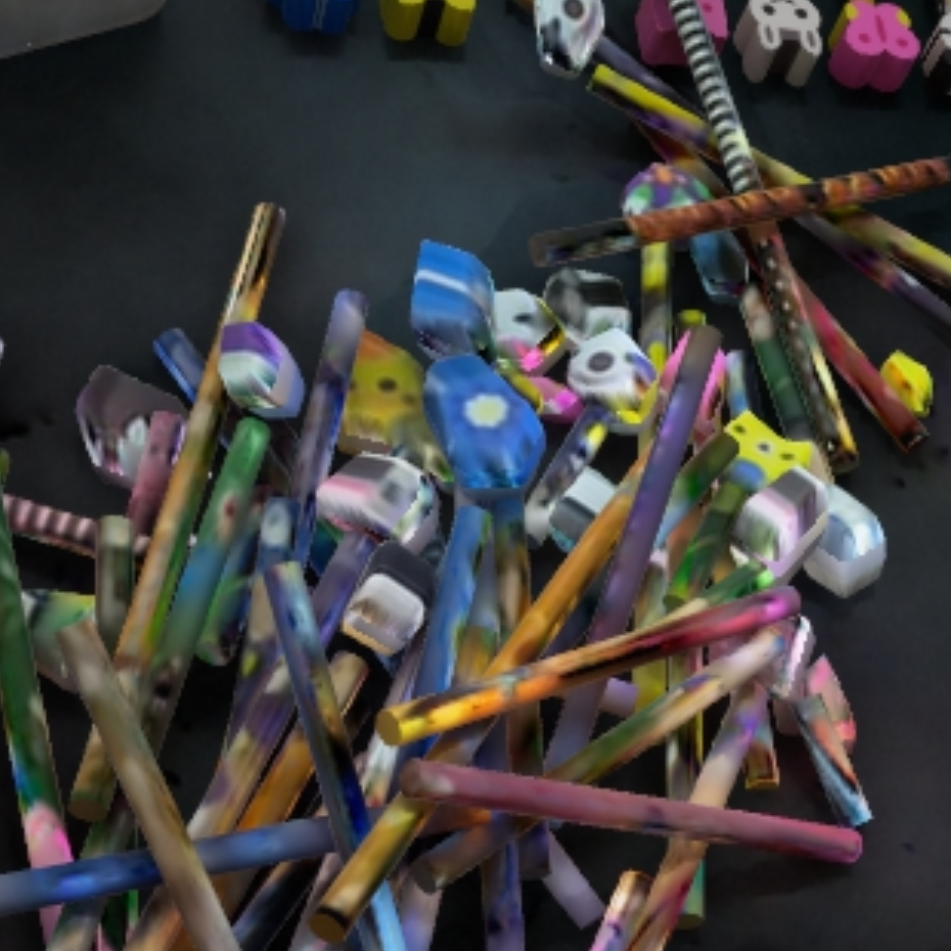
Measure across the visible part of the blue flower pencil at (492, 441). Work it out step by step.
Actual size ≈ 3.3 cm
Opposite edges: (451, 357), (520, 496)
Size in the image = √((520 − 451)² + (496 − 357)²) = 155 px
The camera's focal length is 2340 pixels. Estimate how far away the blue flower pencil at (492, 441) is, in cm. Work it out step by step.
Distance = focal length × actual size ÷ size in the image = 2340 × 3.3 ÷ 155 = 49.8 cm
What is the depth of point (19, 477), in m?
0.506
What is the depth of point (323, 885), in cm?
45.7
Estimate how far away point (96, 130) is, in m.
0.556
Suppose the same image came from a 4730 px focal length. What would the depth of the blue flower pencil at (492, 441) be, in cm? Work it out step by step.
Distance = focal length × actual size ÷ size in the image = 4730 × 3.3 ÷ 155 = 100.7 cm
